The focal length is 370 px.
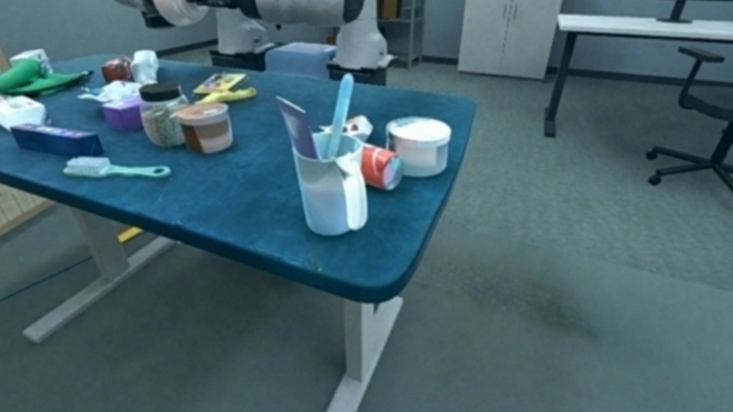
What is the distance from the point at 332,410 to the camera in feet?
3.325

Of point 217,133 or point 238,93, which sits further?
point 238,93

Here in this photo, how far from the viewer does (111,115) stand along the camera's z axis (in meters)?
0.719

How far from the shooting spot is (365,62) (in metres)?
1.110

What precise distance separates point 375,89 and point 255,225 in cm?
63.3

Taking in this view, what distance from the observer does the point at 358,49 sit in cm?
109.3

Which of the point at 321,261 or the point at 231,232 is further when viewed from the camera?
the point at 231,232

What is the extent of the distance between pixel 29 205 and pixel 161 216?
1.712 metres

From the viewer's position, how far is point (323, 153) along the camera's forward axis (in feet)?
1.509

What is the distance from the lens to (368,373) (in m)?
1.098

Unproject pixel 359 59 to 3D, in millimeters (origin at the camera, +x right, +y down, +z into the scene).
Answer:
(-23, -451, 1105)

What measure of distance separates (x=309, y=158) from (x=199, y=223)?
18.8 centimetres

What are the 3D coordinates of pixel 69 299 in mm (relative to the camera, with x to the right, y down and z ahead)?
(-1026, 315, 1320)

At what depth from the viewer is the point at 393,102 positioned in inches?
34.84

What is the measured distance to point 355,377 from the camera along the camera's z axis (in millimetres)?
1072

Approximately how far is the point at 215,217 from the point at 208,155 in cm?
20.1

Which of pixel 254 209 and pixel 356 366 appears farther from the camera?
pixel 356 366
